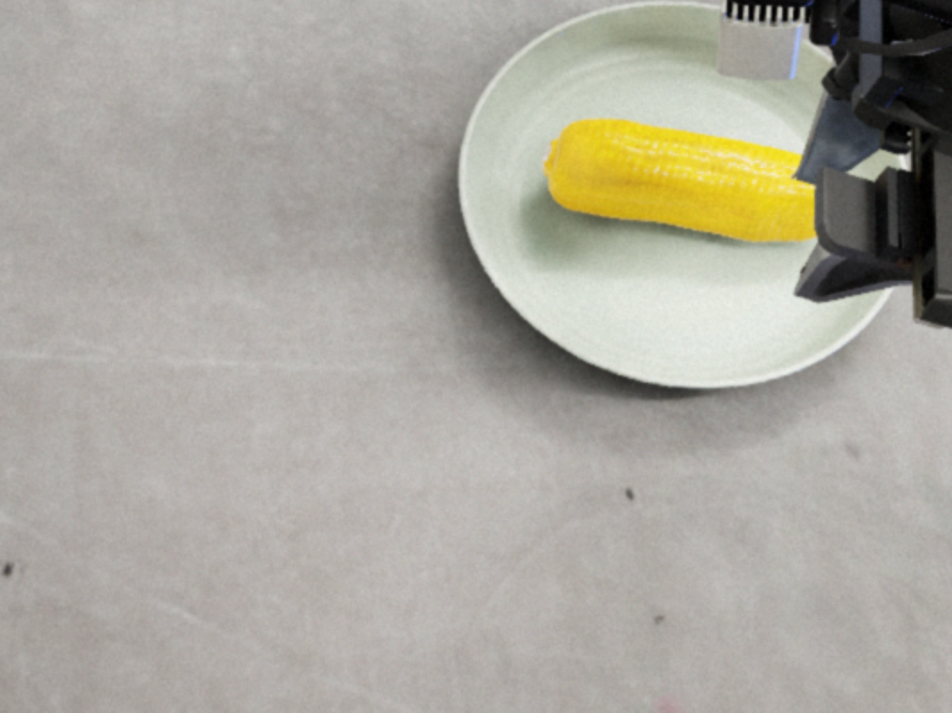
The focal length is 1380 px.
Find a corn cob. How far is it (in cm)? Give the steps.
Position in the image: (608, 159)
Edge pixels: (674, 225), (690, 132)
Span in pixels = sqrt((690 - 674)^2 + (225 - 132)^2) = 94 px
True span: about 4.0 cm
Depth = focal length * true span / span in pixels = 1380 * 4.0 / 94 = 58.7 cm
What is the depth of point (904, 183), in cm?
40.6
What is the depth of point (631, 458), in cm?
56.0
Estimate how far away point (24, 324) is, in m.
0.57
